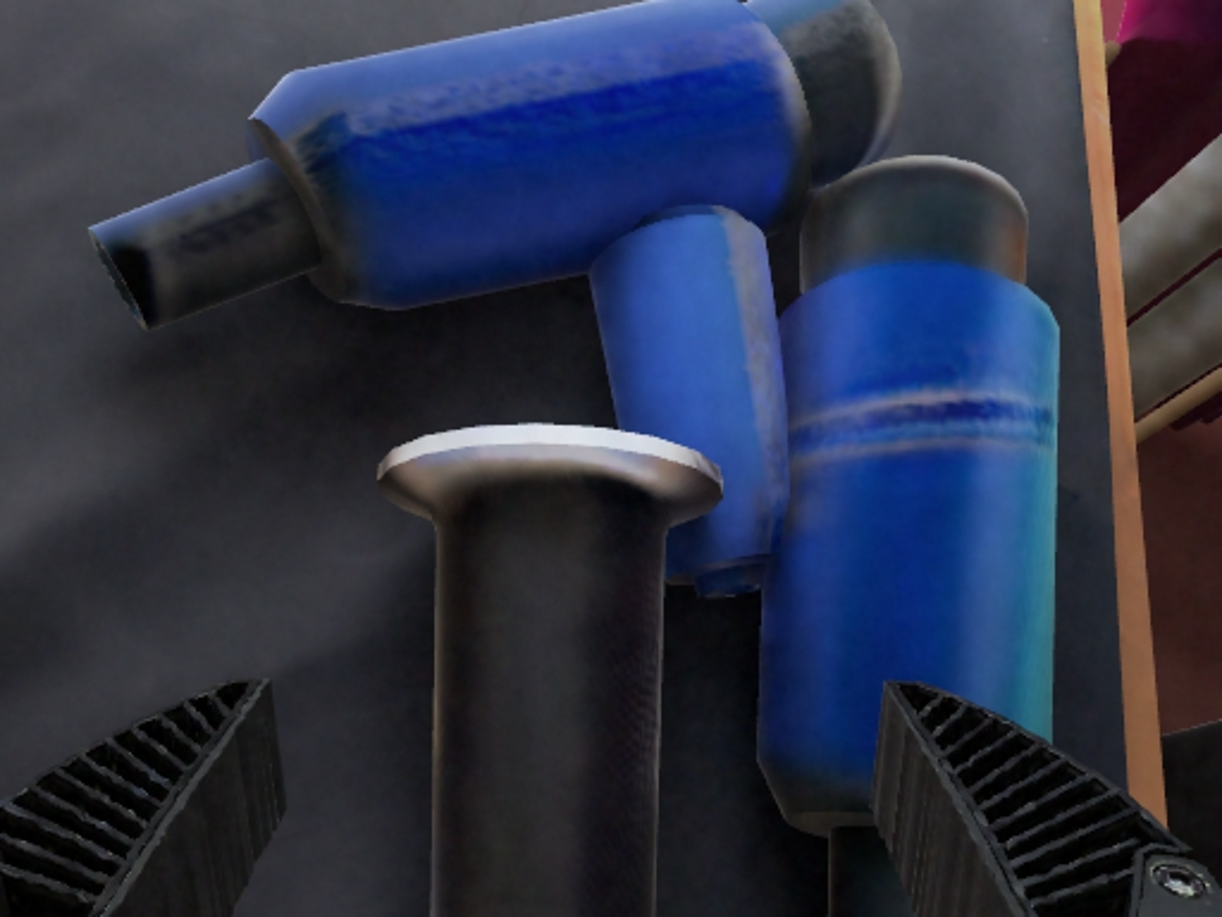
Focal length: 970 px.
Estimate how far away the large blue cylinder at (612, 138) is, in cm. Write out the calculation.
Real size ≈ 24.0 cm
Edges: (92, 241), (901, 81)
Size in pixels = √((901 − 92)² + (241 − 81)²) = 825 px
Depth = focal length × real size / size in pixels = 970 × 24.0 / 825 = 28.2 cm
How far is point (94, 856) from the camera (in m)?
0.119
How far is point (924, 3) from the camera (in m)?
0.448
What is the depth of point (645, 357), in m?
0.265
